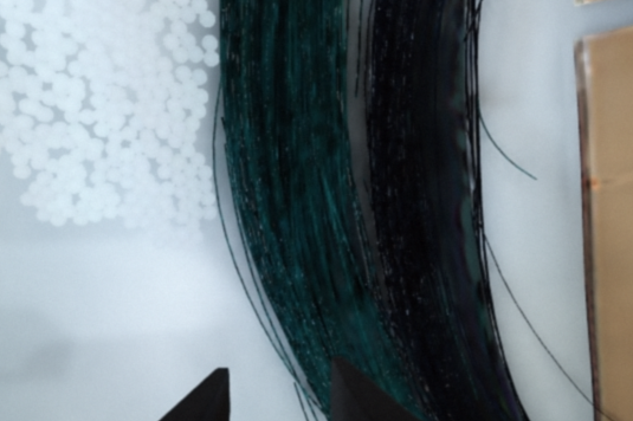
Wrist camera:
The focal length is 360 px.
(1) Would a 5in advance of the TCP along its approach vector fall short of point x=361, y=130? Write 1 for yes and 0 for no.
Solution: 0
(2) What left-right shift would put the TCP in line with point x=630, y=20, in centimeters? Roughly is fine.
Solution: 13cm right.
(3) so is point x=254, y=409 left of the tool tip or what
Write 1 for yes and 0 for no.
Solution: 1
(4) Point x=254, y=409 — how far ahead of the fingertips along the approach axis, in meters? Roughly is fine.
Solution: 0.07m.
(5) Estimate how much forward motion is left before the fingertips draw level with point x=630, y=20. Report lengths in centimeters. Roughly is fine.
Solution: 7cm.
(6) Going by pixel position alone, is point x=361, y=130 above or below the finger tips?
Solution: Above.
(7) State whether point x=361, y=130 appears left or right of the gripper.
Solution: Right.
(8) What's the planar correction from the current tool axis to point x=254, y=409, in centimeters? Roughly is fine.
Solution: 1cm left, then 7cm down.
